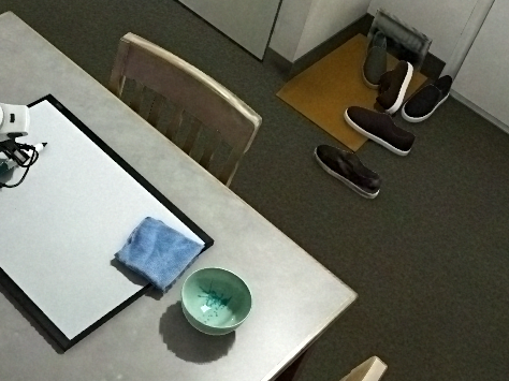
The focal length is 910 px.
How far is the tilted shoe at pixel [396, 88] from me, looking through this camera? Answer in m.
3.58
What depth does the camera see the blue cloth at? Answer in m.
1.94
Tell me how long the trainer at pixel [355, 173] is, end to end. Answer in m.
0.27
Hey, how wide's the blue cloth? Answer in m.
0.14
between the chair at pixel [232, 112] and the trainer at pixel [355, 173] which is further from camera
trainer
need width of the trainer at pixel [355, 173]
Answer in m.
0.12
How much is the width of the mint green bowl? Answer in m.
0.15
